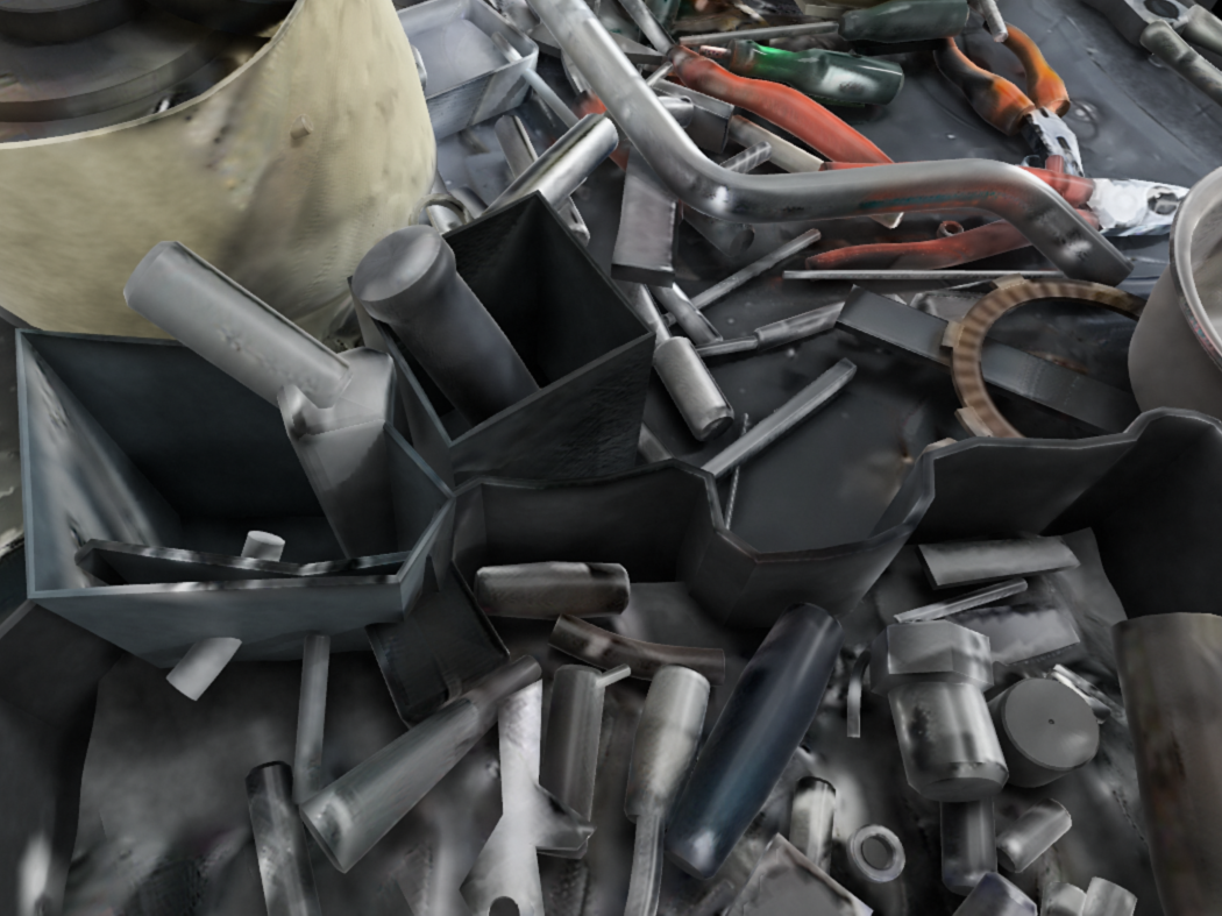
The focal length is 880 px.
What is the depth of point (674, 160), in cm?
40.9
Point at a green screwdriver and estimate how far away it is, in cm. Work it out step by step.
Position in the image: (857, 70)
Edges: (724, 59), (903, 85)
Apparent span = √((903 − 724)² + (85 − 59)²) = 181 px
Real span ≈ 10.3 cm
Distance from the camera = focal length × real span ÷ apparent span = 880 × 10.3 ÷ 181 = 50.1 cm
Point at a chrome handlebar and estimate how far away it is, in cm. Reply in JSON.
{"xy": [609, 65], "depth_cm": 42.8}
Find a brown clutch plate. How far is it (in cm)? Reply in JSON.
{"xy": [975, 402], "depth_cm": 36.5}
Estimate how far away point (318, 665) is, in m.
0.268
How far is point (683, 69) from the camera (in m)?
0.486
